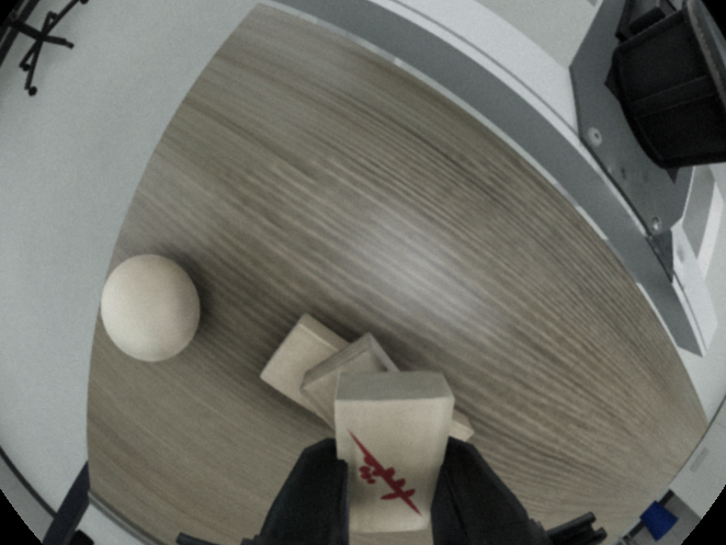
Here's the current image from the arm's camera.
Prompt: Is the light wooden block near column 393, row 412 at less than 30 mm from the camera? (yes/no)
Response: No

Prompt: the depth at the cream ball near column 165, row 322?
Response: ~81 mm

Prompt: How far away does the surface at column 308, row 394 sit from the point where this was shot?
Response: ~91 mm

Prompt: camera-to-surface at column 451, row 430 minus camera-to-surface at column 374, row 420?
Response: ~46 mm

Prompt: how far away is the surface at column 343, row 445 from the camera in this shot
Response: ~67 mm

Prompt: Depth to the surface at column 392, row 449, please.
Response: ~67 mm

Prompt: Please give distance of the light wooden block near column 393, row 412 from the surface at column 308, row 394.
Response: ~37 mm

